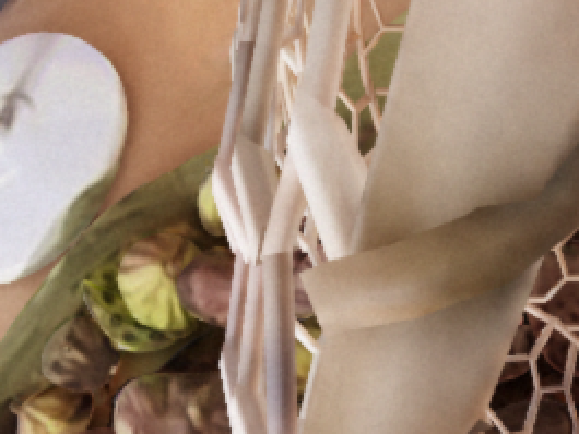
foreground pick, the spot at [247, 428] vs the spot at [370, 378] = spot at [370, 378]
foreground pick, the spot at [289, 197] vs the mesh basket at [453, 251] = mesh basket at [453, 251]
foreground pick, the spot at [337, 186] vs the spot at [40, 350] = spot at [337, 186]
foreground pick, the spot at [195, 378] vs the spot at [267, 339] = spot at [267, 339]
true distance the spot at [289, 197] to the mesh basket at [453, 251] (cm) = 4.4
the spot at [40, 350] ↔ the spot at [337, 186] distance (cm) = 109.7
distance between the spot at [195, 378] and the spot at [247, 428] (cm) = 81.6
